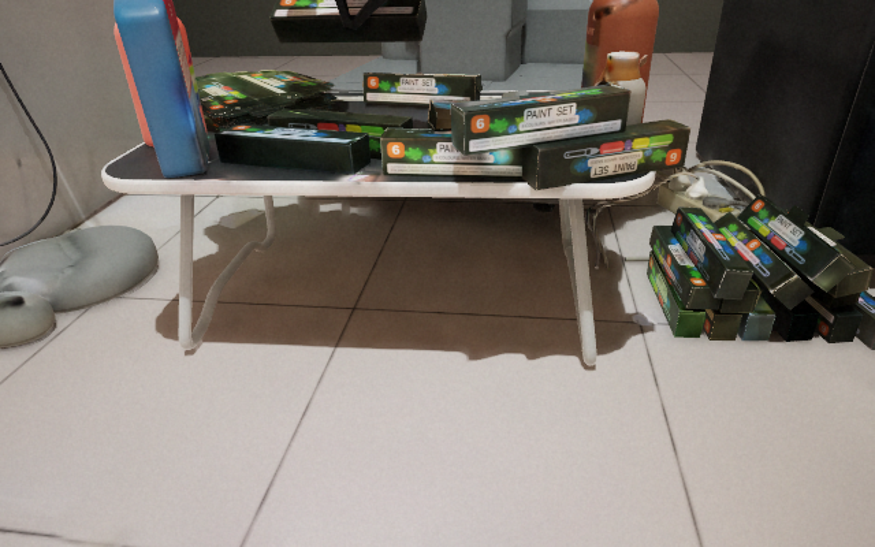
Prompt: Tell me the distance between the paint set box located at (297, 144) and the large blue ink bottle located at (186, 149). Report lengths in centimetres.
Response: From the paint set box located at (297, 144) to the large blue ink bottle located at (186, 149) it is 11.8cm.

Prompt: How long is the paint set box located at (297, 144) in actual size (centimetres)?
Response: A ruler laid along the paint set box located at (297, 144) would read about 18.0cm.

